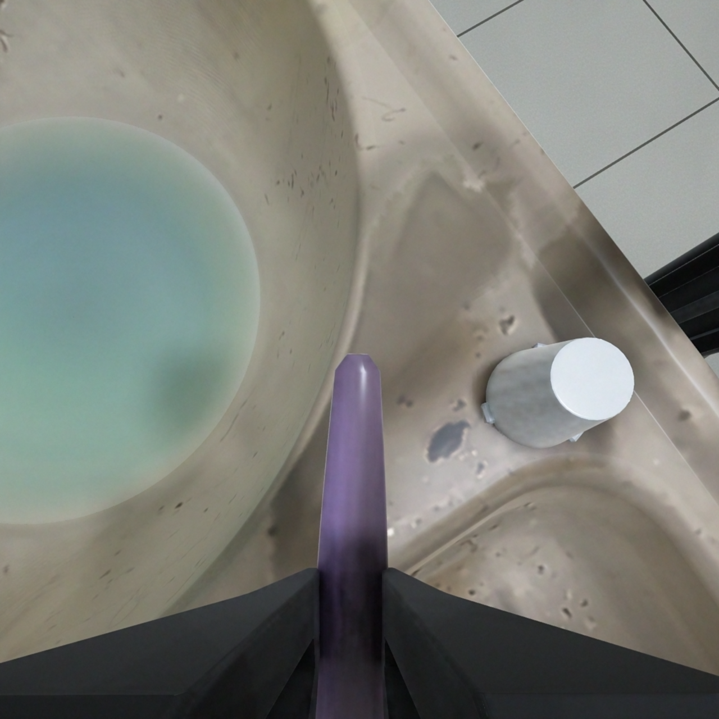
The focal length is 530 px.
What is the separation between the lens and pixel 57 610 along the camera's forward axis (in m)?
0.28

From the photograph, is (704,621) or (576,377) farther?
(704,621)

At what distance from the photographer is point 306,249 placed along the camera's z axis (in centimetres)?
32.6

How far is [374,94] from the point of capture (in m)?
0.23

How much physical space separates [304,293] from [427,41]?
0.502 feet

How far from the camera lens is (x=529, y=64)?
1.26m

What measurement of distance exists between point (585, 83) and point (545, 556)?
132.3 centimetres

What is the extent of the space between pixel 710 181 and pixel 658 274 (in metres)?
0.87

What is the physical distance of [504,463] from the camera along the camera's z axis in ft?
0.65

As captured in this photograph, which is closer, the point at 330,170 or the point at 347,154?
the point at 347,154

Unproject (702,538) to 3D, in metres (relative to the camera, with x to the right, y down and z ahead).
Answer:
(0.123, 0.064, 0.192)

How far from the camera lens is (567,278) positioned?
20.8cm

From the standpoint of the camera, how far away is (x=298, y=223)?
0.34m

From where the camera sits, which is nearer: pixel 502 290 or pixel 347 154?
pixel 502 290

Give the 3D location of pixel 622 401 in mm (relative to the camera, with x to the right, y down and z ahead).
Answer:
(74, 12, 150)

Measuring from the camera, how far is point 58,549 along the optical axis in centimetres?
33.0

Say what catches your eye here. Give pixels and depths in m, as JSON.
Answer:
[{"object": "small cylinder", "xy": [530, 413], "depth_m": 0.169}]

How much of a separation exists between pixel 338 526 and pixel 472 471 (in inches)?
4.31
